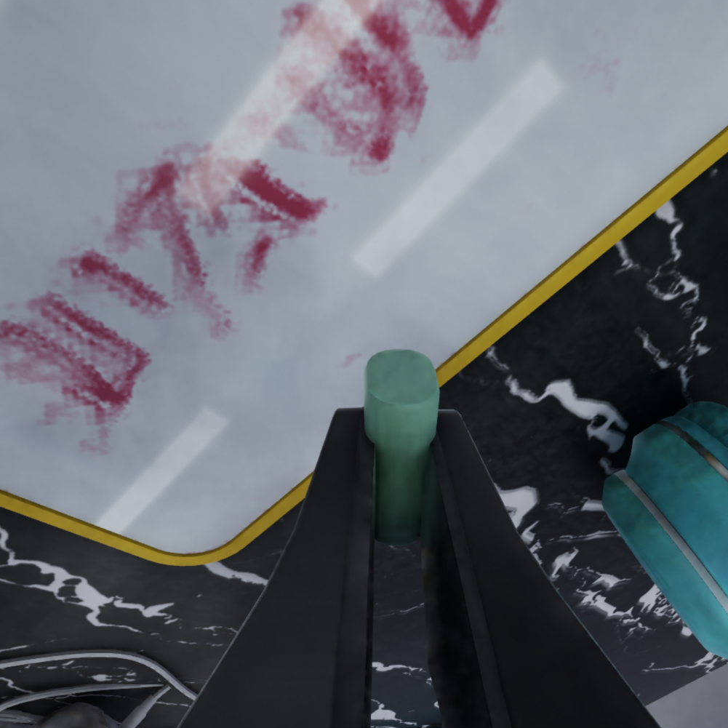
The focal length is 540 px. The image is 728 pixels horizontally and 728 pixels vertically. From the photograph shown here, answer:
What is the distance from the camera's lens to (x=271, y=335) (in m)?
0.151

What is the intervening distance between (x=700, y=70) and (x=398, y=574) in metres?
0.210

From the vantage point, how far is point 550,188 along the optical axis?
13.9cm

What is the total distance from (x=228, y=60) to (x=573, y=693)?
12.0 centimetres

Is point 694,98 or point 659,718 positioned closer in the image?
point 694,98

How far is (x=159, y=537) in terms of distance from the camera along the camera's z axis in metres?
0.192

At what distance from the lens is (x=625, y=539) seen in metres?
0.183

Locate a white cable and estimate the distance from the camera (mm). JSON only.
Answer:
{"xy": [169, 678], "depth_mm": 254}

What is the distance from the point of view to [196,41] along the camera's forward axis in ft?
0.354

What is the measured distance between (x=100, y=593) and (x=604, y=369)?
20.9 centimetres

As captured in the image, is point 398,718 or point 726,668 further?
point 726,668

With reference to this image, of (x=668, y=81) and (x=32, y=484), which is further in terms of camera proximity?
(x=32, y=484)

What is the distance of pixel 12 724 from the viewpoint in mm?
280

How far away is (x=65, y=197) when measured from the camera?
121 mm

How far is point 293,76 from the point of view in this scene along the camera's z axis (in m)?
0.114

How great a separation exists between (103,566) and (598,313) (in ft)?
0.654

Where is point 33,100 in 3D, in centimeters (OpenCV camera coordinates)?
(-6.7, -5.3, 10.9)

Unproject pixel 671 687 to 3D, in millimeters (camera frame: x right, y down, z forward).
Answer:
(220, 232, 385)
